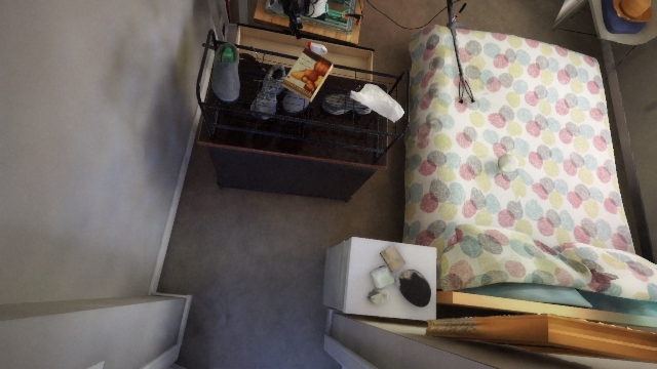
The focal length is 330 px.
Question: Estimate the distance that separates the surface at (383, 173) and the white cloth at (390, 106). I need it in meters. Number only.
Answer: 1.2

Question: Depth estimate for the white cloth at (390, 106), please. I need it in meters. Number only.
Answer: 1.4

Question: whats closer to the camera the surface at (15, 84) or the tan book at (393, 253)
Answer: surface at (15, 84)

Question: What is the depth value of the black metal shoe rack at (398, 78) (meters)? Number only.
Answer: 1.5

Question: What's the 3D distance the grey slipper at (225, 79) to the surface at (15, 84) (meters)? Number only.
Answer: 0.6

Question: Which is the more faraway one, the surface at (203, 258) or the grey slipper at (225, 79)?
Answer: surface at (203, 258)

